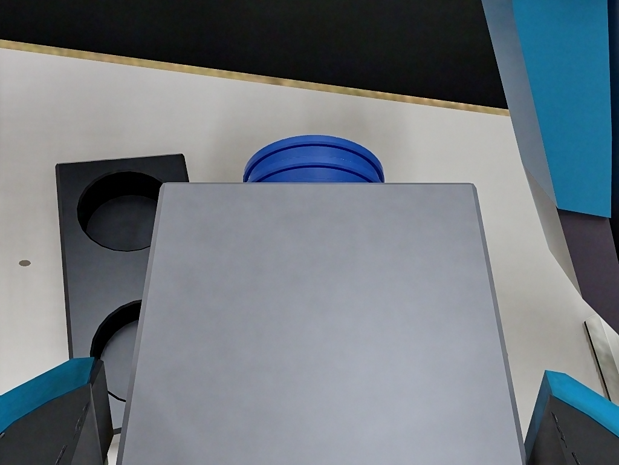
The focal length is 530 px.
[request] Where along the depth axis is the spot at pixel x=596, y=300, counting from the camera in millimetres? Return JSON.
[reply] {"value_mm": 150}
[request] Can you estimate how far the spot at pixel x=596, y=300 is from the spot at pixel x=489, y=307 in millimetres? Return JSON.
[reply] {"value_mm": 67}
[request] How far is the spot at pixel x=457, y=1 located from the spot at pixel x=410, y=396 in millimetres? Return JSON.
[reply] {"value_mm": 434}
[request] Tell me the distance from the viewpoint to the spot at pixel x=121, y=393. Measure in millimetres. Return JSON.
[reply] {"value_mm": 244}
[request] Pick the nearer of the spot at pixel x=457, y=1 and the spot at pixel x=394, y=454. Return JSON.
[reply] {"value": "spot at pixel x=394, y=454"}
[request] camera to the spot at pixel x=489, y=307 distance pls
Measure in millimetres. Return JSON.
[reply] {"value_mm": 102}
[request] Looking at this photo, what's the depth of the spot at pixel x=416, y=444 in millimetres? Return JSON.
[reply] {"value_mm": 90}
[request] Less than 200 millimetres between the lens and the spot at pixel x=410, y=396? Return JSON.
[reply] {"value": true}
